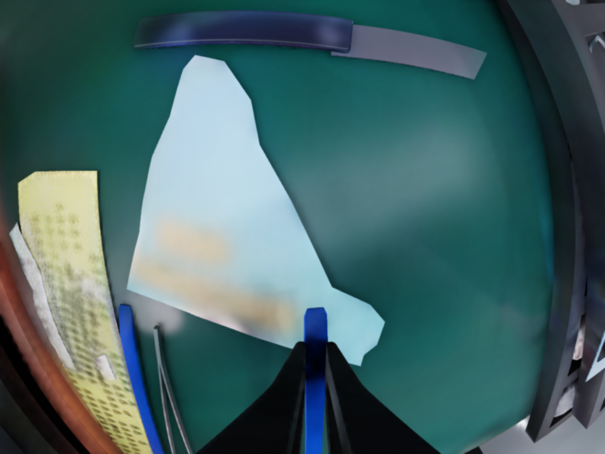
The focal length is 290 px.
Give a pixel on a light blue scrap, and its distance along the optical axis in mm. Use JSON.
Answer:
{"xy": [238, 241], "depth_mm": 113}

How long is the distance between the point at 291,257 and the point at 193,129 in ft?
0.21

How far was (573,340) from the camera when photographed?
0.12 metres

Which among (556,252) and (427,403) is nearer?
(556,252)

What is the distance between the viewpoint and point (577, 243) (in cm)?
10.2

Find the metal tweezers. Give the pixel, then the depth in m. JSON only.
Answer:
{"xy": [160, 359], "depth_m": 0.122}

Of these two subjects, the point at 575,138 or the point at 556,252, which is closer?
the point at 575,138

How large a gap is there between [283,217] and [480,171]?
0.09 m

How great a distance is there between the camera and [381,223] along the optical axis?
0.12m

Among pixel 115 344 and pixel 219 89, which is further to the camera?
pixel 115 344

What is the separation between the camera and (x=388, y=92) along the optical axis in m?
0.10

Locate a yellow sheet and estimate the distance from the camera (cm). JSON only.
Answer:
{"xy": [48, 256], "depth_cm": 11.2}

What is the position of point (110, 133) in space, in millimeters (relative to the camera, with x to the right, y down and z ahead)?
(-85, -41, 103)

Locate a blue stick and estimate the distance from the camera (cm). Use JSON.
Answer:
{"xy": [132, 351], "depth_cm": 12.0}

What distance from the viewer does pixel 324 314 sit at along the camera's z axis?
0.10 meters

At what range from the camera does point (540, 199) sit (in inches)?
4.53

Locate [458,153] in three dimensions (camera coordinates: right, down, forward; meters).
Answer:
(0.067, -0.031, 0.110)

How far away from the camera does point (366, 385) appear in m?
0.13

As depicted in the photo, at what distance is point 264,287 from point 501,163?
4.80 inches

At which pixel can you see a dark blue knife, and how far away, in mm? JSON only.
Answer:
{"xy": [292, 32], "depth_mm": 93}

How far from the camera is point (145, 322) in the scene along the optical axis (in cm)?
12.2

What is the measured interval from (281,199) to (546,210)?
0.14m
